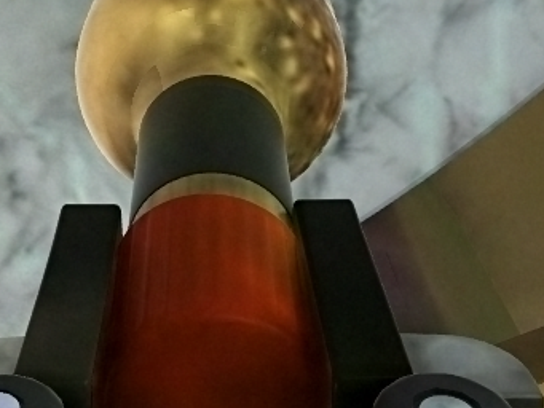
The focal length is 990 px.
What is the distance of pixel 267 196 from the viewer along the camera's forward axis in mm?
118

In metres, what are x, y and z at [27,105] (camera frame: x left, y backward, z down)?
(0.076, -0.303, -0.031)

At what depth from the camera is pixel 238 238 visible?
105 mm

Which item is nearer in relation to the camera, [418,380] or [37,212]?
[418,380]

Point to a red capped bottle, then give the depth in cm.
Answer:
[201,77], 14.5 cm

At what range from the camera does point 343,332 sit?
9.4 centimetres

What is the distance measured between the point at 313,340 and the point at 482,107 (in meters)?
0.232

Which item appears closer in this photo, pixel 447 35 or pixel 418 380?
pixel 418 380

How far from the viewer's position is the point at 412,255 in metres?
0.642

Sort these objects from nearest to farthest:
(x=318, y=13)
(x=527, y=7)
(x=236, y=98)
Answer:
(x=236, y=98)
(x=318, y=13)
(x=527, y=7)

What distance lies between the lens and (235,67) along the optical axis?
0.150 m

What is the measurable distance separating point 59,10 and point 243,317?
215 mm

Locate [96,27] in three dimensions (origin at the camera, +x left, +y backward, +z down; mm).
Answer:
(29, -164, -30)

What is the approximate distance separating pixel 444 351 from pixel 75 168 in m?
0.235

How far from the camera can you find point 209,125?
0.130 metres

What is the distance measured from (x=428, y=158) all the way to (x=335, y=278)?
230mm

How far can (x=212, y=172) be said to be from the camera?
118 millimetres

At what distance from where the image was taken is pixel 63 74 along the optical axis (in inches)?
11.78
